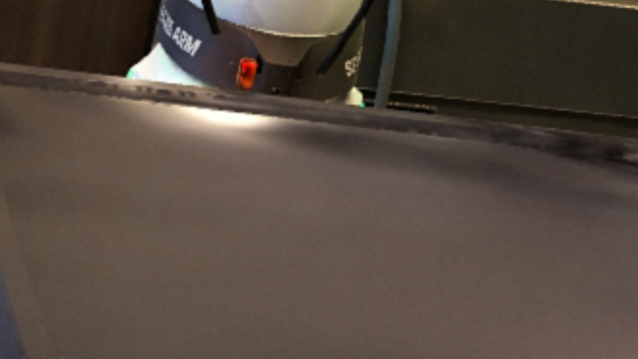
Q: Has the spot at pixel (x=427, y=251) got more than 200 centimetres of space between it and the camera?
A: Yes
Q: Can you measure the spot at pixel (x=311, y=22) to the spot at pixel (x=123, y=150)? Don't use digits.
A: Twenty-six centimetres
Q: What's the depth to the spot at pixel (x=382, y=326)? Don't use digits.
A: Two hundred fifty centimetres
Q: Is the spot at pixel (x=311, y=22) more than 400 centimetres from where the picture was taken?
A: No
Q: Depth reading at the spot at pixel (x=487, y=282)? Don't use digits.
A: Two hundred fifty-eight centimetres
